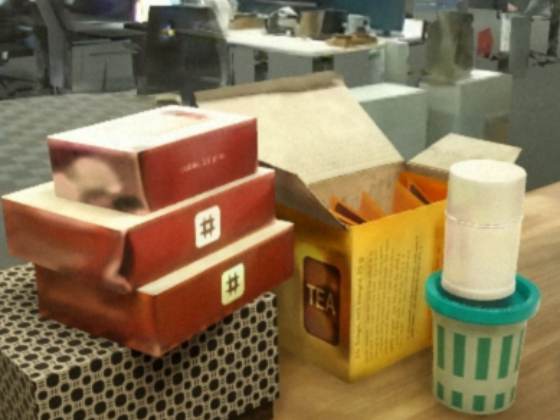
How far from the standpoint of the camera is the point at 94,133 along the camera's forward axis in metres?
0.319

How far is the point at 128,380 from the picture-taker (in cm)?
31.6

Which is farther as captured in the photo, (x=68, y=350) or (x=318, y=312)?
(x=318, y=312)

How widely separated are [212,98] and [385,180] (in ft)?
0.363

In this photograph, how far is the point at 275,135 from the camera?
18.24 inches

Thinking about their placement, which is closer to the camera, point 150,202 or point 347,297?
point 150,202

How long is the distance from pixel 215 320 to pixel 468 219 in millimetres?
114

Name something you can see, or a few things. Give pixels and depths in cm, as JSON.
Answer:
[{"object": "green striped tub", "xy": [481, 383], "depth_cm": 36.6}, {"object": "small plain white bottle", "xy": [484, 265], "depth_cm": 35.3}, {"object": "red box", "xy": [107, 311], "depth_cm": 31.4}]

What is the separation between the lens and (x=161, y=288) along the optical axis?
0.302m

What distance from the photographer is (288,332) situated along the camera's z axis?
0.431m

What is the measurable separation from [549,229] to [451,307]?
282 millimetres

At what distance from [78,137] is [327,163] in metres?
0.183

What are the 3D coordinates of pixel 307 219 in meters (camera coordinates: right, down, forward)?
(0.013, 0.005, 0.400)

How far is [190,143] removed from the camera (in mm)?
314

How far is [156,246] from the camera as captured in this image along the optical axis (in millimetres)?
305

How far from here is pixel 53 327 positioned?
330mm

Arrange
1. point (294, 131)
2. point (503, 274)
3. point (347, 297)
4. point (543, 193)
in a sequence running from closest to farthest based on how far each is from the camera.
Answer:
point (503, 274) → point (347, 297) → point (294, 131) → point (543, 193)

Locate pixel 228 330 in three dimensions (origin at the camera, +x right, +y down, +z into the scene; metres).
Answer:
(-0.021, 0.050, 0.342)
